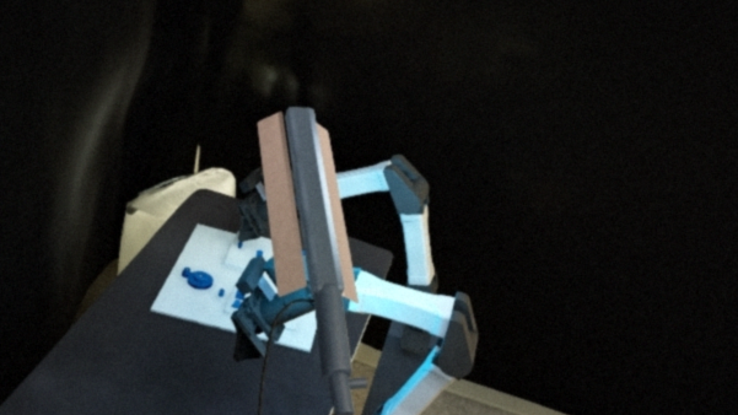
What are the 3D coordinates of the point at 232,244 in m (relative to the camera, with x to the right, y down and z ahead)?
(-0.359, 0.099, 2.224)

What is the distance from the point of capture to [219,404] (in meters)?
1.773

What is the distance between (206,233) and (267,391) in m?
0.577

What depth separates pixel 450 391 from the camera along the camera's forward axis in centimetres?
322.6

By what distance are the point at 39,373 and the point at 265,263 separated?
0.567m

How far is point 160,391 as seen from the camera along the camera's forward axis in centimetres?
176.6

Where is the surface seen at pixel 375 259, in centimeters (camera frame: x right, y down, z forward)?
(1.7, 14.6, 235.8)

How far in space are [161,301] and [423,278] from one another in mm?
625

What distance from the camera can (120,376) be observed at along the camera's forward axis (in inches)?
69.88

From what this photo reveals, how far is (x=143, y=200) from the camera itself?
3.122 metres

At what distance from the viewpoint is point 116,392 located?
1.735 metres

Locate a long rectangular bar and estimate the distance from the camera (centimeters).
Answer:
[318,174], 139.2 centimeters

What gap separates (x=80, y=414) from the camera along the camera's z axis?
5.468ft

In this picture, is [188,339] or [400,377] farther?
[400,377]

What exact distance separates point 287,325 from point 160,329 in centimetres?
29.5

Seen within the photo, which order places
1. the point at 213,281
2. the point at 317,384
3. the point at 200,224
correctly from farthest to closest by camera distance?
the point at 200,224
the point at 213,281
the point at 317,384

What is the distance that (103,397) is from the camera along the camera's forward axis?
1717 mm

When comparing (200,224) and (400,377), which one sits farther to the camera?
(200,224)
